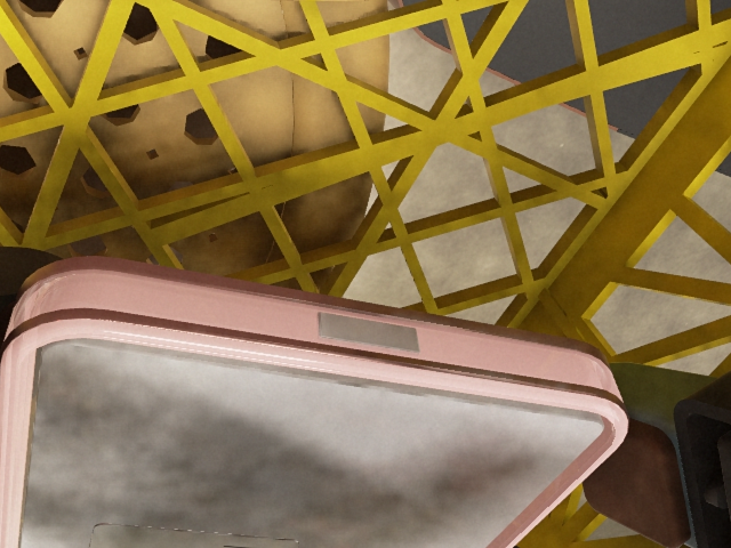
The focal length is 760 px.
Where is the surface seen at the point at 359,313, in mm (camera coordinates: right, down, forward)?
(-1, 5, 94)

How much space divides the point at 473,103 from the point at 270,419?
8.3 cm

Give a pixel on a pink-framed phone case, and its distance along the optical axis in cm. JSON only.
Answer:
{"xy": [135, 291], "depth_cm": 8.4}

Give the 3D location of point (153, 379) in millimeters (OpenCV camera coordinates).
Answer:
(-25, 12, 89)

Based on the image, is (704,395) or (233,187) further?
(233,187)

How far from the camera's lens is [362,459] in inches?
4.17

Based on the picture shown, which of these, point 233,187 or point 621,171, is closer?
point 233,187

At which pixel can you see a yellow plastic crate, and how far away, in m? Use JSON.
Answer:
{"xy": [634, 190], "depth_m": 0.171}

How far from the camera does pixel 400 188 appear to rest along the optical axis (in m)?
0.159

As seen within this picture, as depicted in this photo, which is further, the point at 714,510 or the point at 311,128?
the point at 311,128

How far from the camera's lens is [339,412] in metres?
0.097

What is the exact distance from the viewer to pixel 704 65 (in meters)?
0.159

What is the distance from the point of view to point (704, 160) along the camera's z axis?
0.518 feet

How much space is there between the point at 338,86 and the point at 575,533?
10.4cm

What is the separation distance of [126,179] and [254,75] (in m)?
0.034

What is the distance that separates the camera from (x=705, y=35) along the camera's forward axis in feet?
0.508

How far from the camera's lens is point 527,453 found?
0.357 ft

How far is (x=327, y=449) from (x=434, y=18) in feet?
0.266

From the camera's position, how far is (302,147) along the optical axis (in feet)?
0.514
